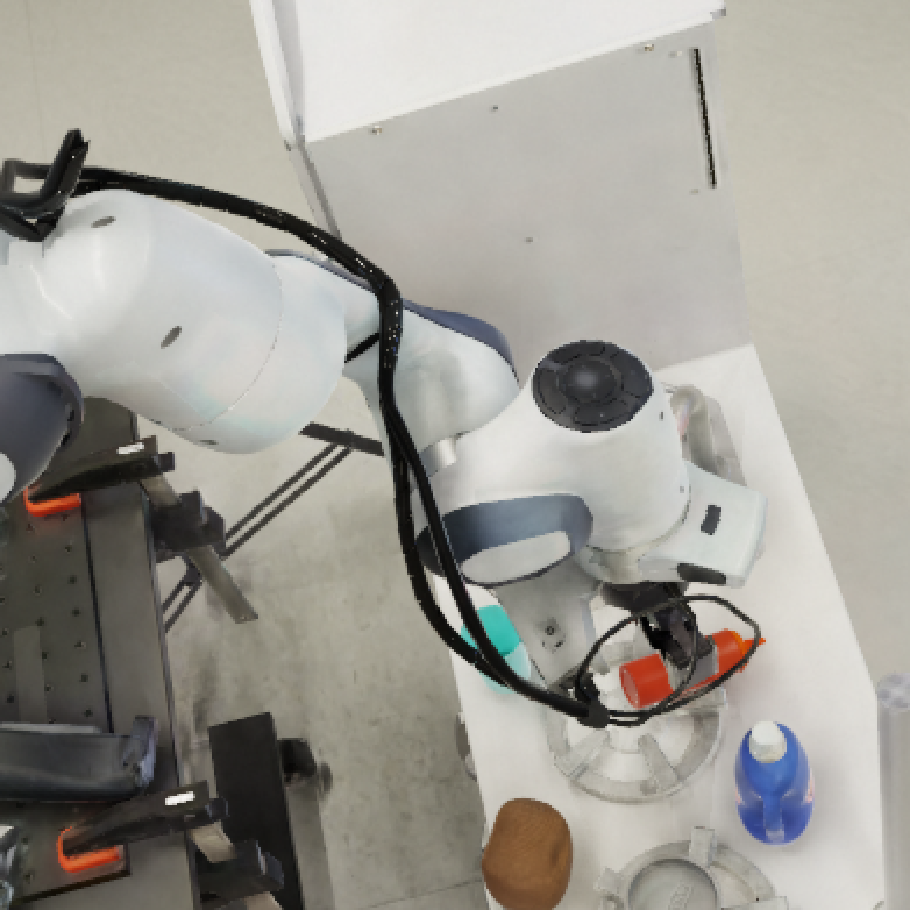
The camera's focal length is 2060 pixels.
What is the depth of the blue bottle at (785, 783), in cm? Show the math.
Actual span ≈ 5.5 cm
Endpoints: (735, 787), (814, 781)
Apparent span = √((814 − 735)² + (787 − 781)²) = 79 px
Depth = focal length × actual span / apparent span = 2060 × 5.5 / 79 = 143.4 cm
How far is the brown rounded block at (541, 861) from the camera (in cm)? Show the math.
Actual span ≈ 6.4 cm
Endpoints: (486, 843), (572, 872)
Apparent span = √((572 − 486)² + (872 − 843)²) = 91 px
Depth = focal length × actual span / apparent span = 2060 × 6.4 / 91 = 144.9 cm
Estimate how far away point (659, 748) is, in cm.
152.0
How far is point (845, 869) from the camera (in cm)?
146.1
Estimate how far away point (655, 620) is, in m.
1.402
